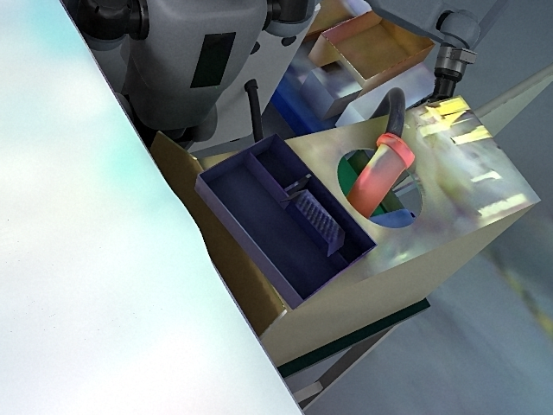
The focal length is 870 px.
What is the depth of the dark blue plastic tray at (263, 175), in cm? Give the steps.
Physical span ≈ 27.1 cm
Opposite edges: (234, 154), (335, 277)
Apparent span = √((335 − 234)² + (277 − 154)²) = 159 px
Depth = focal length × physical span ÷ apparent span = 870 × 27.1 ÷ 159 = 148.3 cm
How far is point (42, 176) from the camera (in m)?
1.306
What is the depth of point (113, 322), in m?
1.220
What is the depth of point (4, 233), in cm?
123.5
